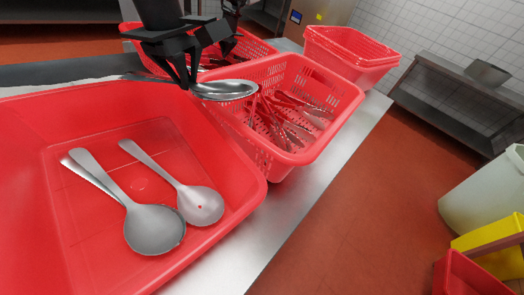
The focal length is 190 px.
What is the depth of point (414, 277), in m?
1.210
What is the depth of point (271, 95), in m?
0.722
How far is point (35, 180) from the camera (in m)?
0.320
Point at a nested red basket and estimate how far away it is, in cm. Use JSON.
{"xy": [348, 40], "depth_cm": 110.0}
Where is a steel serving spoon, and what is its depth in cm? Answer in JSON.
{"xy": [222, 90], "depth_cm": 34.8}
